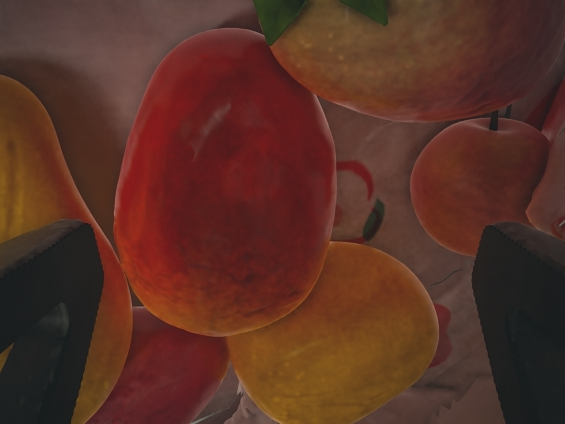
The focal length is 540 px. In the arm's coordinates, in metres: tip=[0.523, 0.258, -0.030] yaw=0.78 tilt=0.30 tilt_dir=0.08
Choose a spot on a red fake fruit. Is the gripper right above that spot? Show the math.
Red fake fruit: at (260, 244)
Going straight down, the gripper lands at: (259, 163)
Gap right in the image: about -0.001 m
Gap up in the image: about -0.018 m
Image right, in the arm's axes = (cos(yaw), sin(yaw)) = (cos(0.78), sin(0.78)) = (0.711, 0.703)
Image up, in the arm's axes = (-sin(yaw), cos(yaw)) = (-0.703, 0.711)
Move = gap right * image right + gap up * image up = -0.001 * (0.711, 0.703) + (-0.018) * (-0.703, 0.711) = (0.012, -0.014) m
Target = tip + move = (0.523, 0.258) + (0.012, -0.014) = (0.535, 0.244) m
Length of the move = sqrt(0.012^2 + (-0.014)^2) = 0.018 m
Lined up (within 0.02 m)? 0.018 < 0.02, so yes
